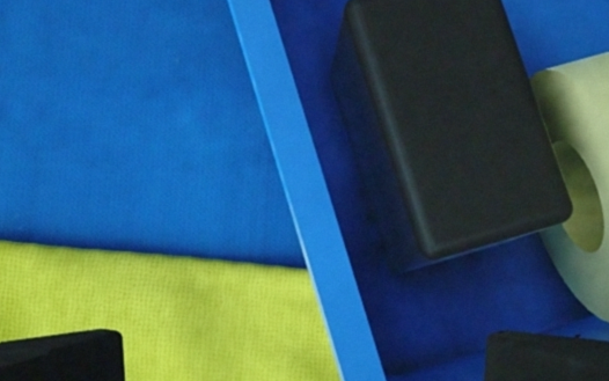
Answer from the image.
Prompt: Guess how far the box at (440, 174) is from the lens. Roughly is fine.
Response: About 20 centimeters from the camera.

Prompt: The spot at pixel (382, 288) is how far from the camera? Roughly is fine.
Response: Roughly 25 centimeters from the viewpoint.

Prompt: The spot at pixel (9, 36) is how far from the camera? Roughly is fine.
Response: That's 33 centimeters.

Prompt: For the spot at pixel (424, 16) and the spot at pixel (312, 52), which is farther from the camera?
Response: The more distant is the spot at pixel (312, 52).

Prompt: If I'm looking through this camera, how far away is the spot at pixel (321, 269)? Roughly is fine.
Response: Estimated at 19 centimeters.

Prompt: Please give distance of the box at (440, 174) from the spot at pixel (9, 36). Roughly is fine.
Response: About 22 centimeters.

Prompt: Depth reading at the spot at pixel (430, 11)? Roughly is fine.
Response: Looks like 20 centimeters.

